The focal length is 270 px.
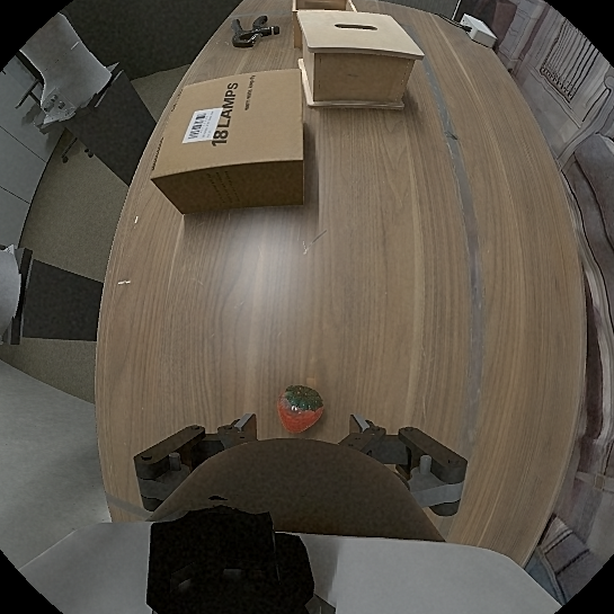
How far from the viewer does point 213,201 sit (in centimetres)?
27.0

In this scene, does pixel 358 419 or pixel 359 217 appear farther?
pixel 359 217

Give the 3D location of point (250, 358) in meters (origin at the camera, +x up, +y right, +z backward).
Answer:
(-0.054, -0.059, -0.273)

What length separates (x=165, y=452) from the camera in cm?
9.4

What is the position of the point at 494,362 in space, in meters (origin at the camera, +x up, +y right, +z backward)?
(-0.067, 0.231, -0.271)

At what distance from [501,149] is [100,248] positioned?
1.758 m

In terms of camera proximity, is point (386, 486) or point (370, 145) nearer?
point (386, 486)

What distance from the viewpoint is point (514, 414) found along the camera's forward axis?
261mm

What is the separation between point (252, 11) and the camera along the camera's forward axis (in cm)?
38.3

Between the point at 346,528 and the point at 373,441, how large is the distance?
9.7cm

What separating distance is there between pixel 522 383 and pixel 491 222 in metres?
0.222

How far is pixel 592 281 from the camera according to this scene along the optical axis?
0.898 feet

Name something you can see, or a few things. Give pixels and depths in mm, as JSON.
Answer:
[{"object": "red strawberry", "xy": [300, 407], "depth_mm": 224}, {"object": "black grip strengthener", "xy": [255, 36], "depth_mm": 336}, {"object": "light wooden box", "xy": [335, 56], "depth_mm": 230}, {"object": "brown cardboard package", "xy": [214, 147], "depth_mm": 213}]

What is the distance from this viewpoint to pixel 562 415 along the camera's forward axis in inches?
10.13

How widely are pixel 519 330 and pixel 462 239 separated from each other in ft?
0.475

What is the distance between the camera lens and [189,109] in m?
0.221

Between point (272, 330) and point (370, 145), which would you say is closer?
point (272, 330)

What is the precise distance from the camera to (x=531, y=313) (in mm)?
279
